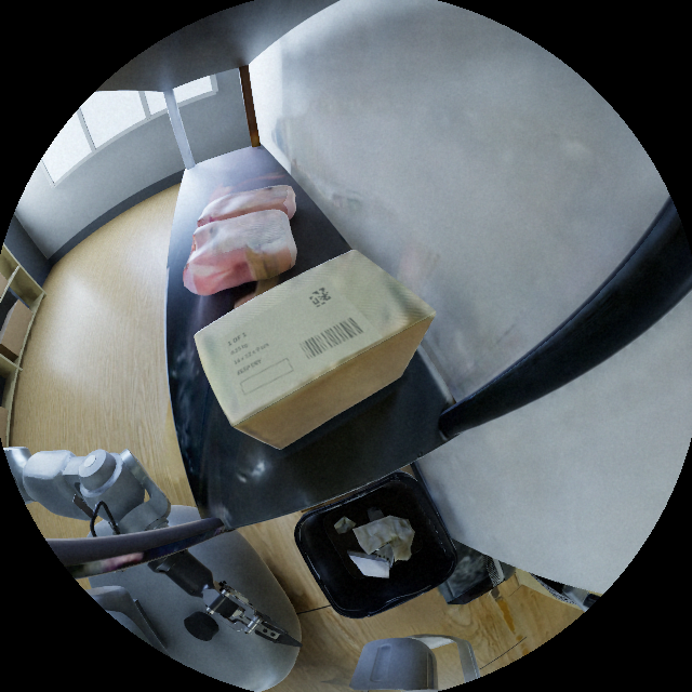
**Question:** Estimate the distance between the camera and the crumpled scrap at pixel (395, 540). Tell me briefly.
**Answer:** Around 32.5cm.

**Question:** Which is nearest the camera out of the cardboard box at pixel (296, 328) and the pink packet at pixel (222, 243)? Tell me briefly.
**Answer:** Going with the cardboard box.

**Question:** Estimate the extra distance from the camera to the point at (148, 397) compared with the point at (564, 513). Tell me briefly.
**Answer:** Roughly 54.4cm.

**Question:** Estimate the real-world distance between the pink packet at pixel (222, 243) and the cardboard box at pixel (296, 328). Answer in a sentence.
**Answer:** That's roughly 19.1cm.

**Question:** how far apart the point at (148, 397) and the crumpled scrap at pixel (395, 540)
Tell me briefly.
**Answer:** 86.7cm

**Question:** From the viewpoint of this shot, is the point at (590, 234) under 3cm away? Yes or no?
**Answer:** No

